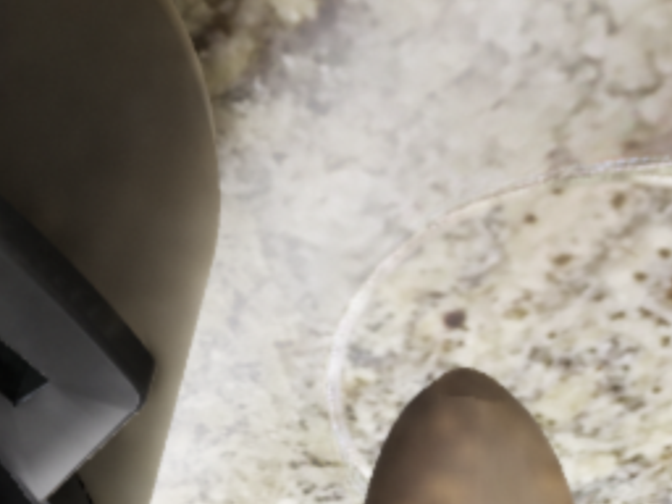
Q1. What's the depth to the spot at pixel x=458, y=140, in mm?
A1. Approximately 367 mm

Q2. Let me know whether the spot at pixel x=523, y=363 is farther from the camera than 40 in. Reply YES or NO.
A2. NO

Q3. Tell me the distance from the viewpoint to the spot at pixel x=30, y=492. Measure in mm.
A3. Approximately 196 mm

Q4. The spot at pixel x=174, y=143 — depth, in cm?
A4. Approximately 28.7 cm

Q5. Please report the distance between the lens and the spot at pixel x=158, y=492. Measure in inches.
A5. Approximately 19.2 in

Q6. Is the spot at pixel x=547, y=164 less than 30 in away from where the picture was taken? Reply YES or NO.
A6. YES

